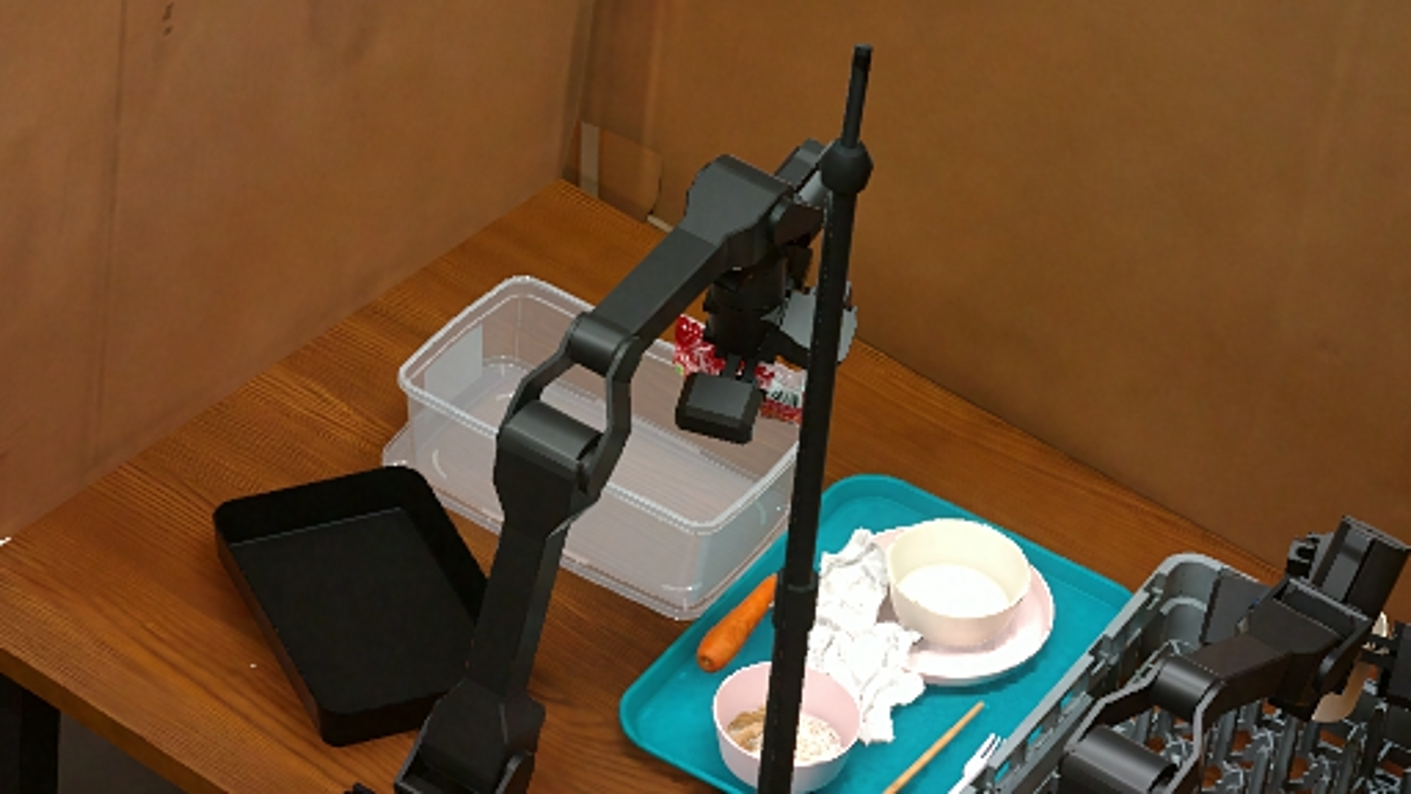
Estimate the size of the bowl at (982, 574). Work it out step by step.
Physical size ≈ 11.8 cm
Edge pixels: (887, 581), (1030, 581)
Size in pixels = 1030 - 887 = 143 px
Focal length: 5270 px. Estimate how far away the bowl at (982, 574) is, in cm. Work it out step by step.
Distance = focal length * physical size / size in pixels = 5270 * 11.8 / 143 = 434.9 cm
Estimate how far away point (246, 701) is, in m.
4.202
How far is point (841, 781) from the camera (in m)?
4.194
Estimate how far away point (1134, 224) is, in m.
4.359
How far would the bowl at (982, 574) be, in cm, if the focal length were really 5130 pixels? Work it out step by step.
Distance = focal length * physical size / size in pixels = 5130 * 11.8 / 143 = 423.3 cm
